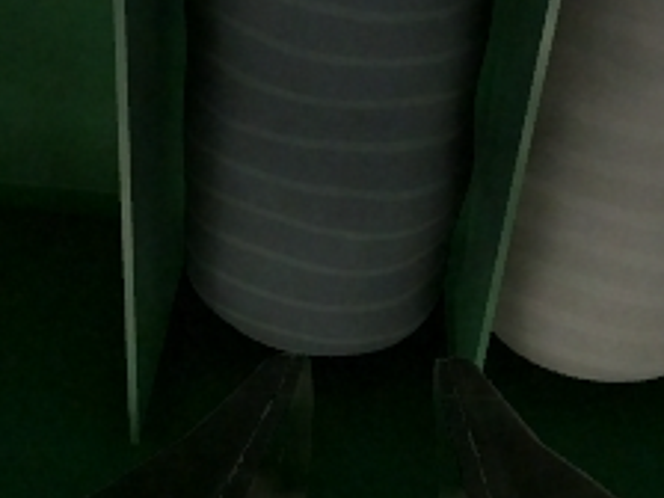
From where the picture was taken, the surface at [117, 247] is about 0.241 m away.
Seen from the camera, the surface at [185, 372] lies at a depth of 0.213 m.
The camera is separated from the surface at [108, 63] by 0.232 m.
The surface at [443, 125] sits 0.182 m from the camera.
